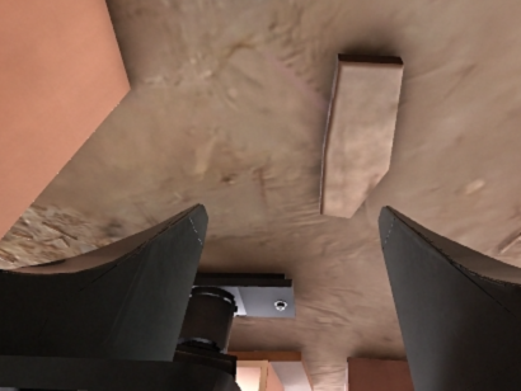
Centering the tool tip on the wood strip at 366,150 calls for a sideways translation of 5.8 centimetres to the right.
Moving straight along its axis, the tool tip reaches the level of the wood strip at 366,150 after 10.9 centimetres.
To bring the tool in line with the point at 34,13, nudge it left.
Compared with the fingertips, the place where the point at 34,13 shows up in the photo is higher.
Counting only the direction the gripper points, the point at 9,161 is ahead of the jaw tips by 1.6 centimetres.
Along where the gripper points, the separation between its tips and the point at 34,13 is 7.6 centimetres.
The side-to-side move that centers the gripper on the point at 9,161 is 13.0 centimetres to the left.
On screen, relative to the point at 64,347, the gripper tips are higher.
